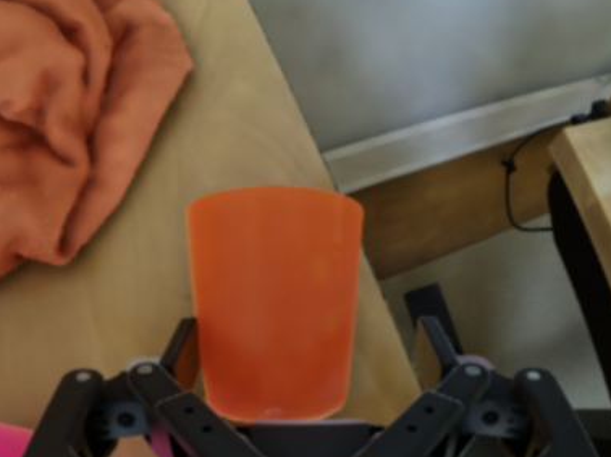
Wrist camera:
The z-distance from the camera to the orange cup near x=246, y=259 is 16.2 centimeters.
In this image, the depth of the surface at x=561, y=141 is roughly 30.7 centimeters.
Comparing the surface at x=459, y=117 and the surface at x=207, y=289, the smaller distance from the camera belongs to the surface at x=207, y=289.
